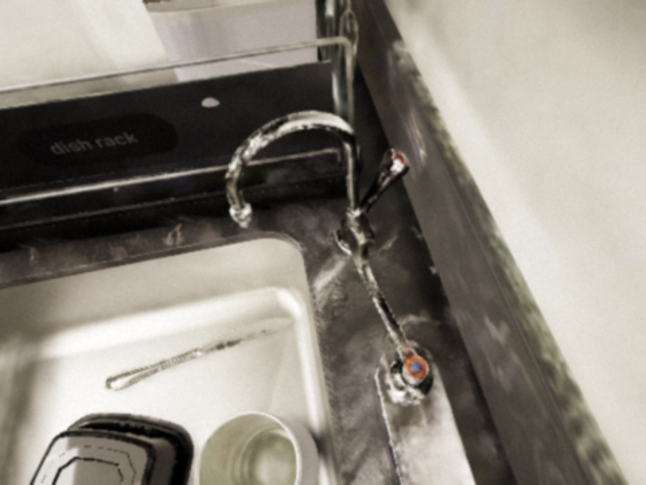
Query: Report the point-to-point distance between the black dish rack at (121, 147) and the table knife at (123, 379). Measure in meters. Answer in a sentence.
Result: The black dish rack at (121, 147) and the table knife at (123, 379) are 0.288 m apart.
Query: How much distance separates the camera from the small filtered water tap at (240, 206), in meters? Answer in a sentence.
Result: The scene depth at the small filtered water tap at (240, 206) is 0.257 m.
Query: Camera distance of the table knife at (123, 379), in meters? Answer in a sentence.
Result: The scene depth at the table knife at (123, 379) is 0.452 m.
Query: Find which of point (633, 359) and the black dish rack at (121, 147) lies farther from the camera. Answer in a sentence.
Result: Of point (633, 359) and the black dish rack at (121, 147), the one sitting further away is the black dish rack at (121, 147).
